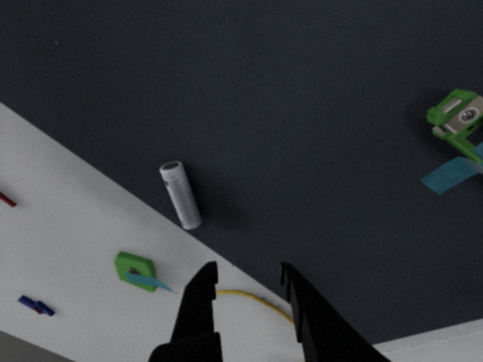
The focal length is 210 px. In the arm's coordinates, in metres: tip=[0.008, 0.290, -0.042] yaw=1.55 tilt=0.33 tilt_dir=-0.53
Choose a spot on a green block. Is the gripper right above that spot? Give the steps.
Green block: at (143, 276)
Where the gripper would land: (262, 218)
Offset right in the picture ~ -0.119 m
Offset up in the picture ~ -0.087 m
Picture right, in the arm's axes = (cos(yaw), sin(yaw)) = (cos(1.55), sin(1.55)) = (0.021, 1.000)
Picture up, in the arm's axes = (-sin(yaw), cos(yaw)) = (-1.000, 0.021)
Move = offset right * picture right + offset up * picture up = -0.119 * (0.021, 1.000) + (-0.087) * (-1.000, 0.021) = (0.085, -0.121) m
Target = tip + move = (0.008, 0.290) + (0.085, -0.121) = (0.093, 0.169) m
Distance to move = sqrt(0.085**2 + (-0.121)**2) = 0.148 m
Lined up (within 0.02 m)? 0.148 >= 0.02, so no
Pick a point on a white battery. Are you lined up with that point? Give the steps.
White battery: at (192, 221)
Where the gripper would land: (262, 218)
Offset right in the picture ~ -0.048 m
Offset up in the picture ~ 0.002 m
Picture right, in the arm's axes = (cos(yaw), sin(yaw)) = (cos(1.55), sin(1.55)) = (0.021, 1.000)
Picture up, in the arm's axes = (-sin(yaw), cos(yaw)) = (-1.000, 0.021)
Move = offset right * picture right + offset up * picture up = -0.048 * (0.021, 1.000) + 0.002 * (-1.000, 0.021) = (-0.003, -0.048) m
Target = tip + move = (0.008, 0.290) + (-0.003, -0.048) = (0.005, 0.242) m
Distance to move = sqrt((-0.003)**2 + (-0.048)**2) = 0.048 m
Lined up (within 0.02 m)? 0.048 >= 0.02, so no
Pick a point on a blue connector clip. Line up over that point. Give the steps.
Blue connector clip: at (24, 299)
Where the gripper would land: (262, 218)
Offset right in the picture ~ -0.351 m
Offset up in the picture ~ -0.205 m
Picture right, in the arm's axes = (cos(yaw), sin(yaw)) = (cos(1.55), sin(1.55)) = (0.021, 1.000)
Picture up, in the arm's axes = (-sin(yaw), cos(yaw)) = (-1.000, 0.021)
Move = offset right * picture right + offset up * picture up = -0.351 * (0.021, 1.000) + (-0.205) * (-1.000, 0.021) = (0.198, -0.355) m
Target = tip + move = (0.008, 0.290) + (0.198, -0.355) = (0.206, -0.065) m
Distance to move = sqrt(0.198**2 + (-0.355)**2) = 0.406 m
Lined up before the move (within 0.02 m)? 0.406 >= 0.02, so no
